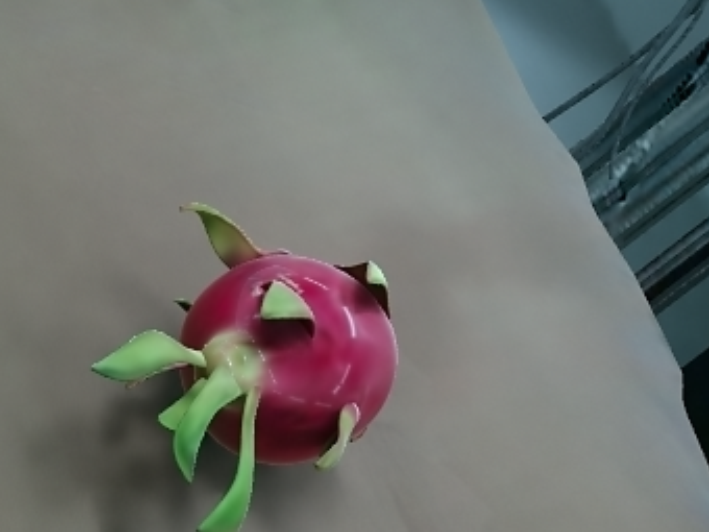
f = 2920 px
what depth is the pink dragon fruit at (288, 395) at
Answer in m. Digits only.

1.39

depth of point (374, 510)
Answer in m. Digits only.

1.52

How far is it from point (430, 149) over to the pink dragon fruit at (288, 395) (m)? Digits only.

0.43

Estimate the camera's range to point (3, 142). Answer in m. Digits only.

1.48

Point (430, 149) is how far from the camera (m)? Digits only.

1.79

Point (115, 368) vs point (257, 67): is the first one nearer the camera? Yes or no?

yes

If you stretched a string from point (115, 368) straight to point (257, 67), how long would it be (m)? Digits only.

0.43

